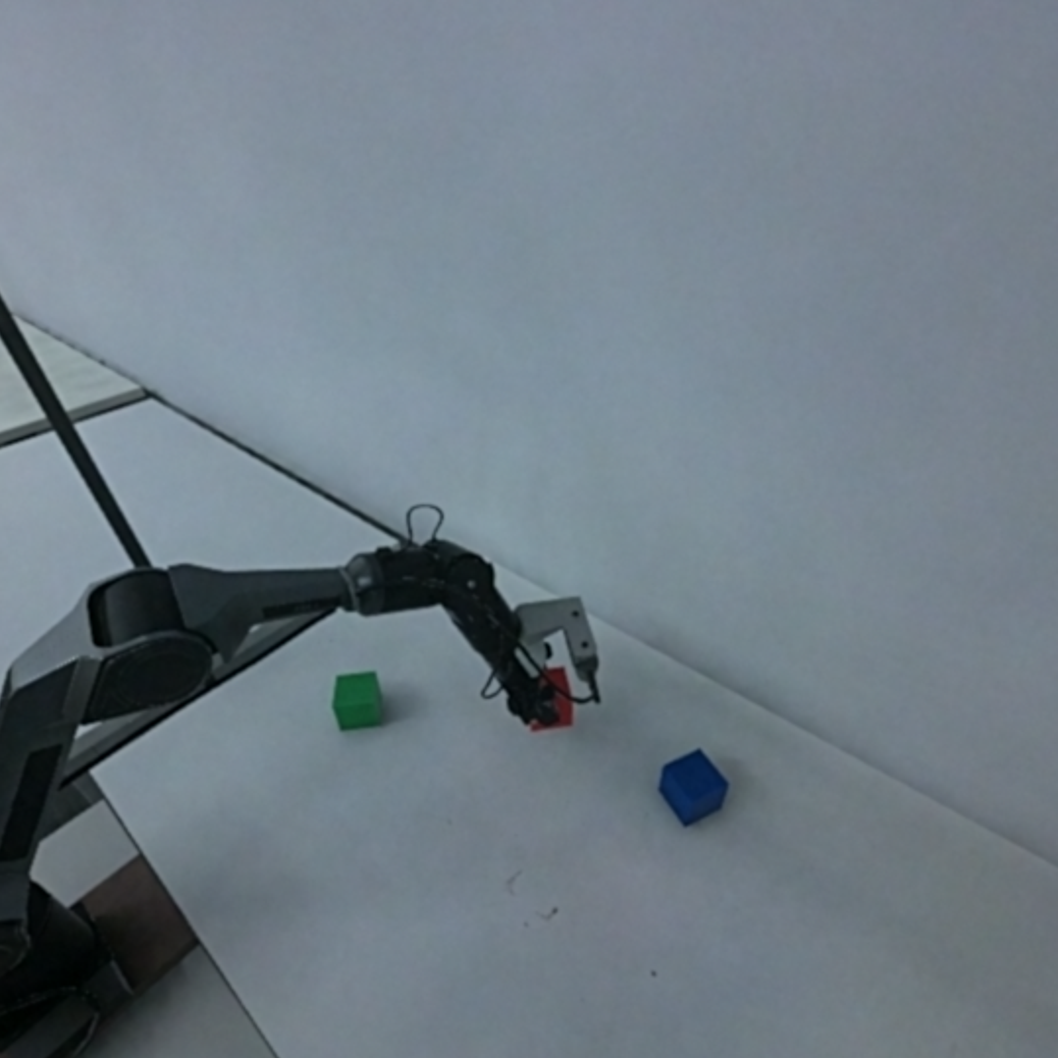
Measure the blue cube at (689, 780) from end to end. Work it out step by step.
Physical span ~ 7.0 cm
Endpoints: (675, 760), (712, 814)
Apparent span = sqrt((712 - 675)**2 + (814 - 760)**2) = 65 px
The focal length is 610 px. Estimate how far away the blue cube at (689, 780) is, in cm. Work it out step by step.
Depth = focal length * physical span / apparent span = 610 * 7.0 / 65 = 65.7 cm
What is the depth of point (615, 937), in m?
0.58
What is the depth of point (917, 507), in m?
0.53
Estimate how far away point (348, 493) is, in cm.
126.2
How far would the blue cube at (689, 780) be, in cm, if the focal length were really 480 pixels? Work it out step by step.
Depth = focal length * physical span / apparent span = 480 * 7.0 / 65 = 51.7 cm
